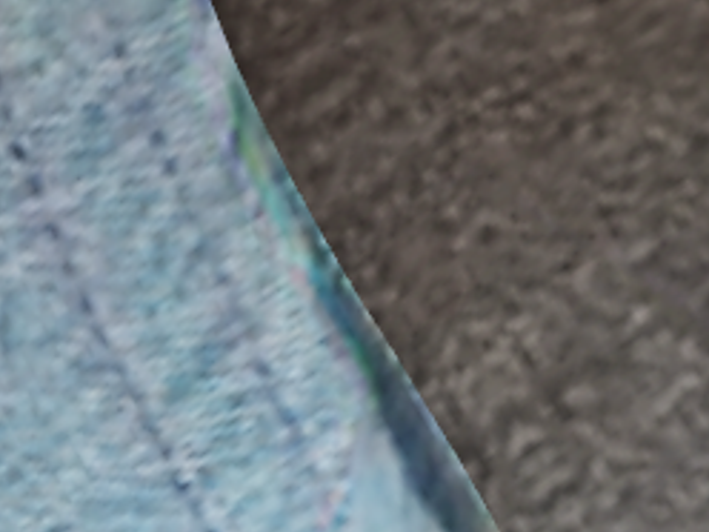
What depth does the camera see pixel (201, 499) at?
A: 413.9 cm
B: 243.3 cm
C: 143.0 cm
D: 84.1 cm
D
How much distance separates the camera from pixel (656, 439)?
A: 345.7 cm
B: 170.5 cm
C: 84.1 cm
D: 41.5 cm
C
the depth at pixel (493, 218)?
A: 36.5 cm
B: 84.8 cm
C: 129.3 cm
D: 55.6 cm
B
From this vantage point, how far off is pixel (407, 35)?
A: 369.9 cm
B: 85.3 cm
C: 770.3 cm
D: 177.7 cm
B
